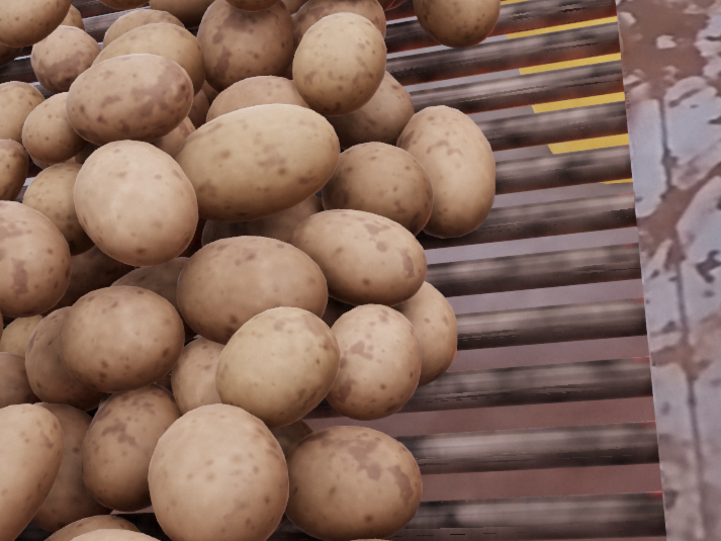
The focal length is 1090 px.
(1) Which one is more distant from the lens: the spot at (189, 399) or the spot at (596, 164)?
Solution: the spot at (596, 164)
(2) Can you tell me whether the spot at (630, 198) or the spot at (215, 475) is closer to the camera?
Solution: the spot at (215, 475)
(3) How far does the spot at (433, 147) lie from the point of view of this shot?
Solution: approx. 545 millimetres
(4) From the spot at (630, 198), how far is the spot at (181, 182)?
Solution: approx. 224 millimetres
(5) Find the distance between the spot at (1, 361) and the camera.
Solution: approx. 538 millimetres
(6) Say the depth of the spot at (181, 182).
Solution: approx. 459 millimetres
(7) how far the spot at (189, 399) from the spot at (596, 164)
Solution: approx. 245 millimetres
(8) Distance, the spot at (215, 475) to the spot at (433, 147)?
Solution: approx. 224 millimetres
